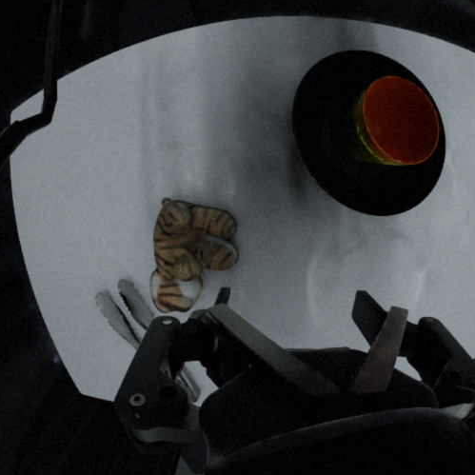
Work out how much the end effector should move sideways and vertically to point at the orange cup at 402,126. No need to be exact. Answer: Right by 12 cm and up by 14 cm.
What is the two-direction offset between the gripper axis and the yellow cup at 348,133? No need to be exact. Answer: Right by 6 cm and up by 12 cm.
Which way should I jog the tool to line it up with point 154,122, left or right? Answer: Left.
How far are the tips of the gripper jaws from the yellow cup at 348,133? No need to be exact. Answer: ~15 cm.
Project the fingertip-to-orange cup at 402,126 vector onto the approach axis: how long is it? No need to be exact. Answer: ~7 cm.
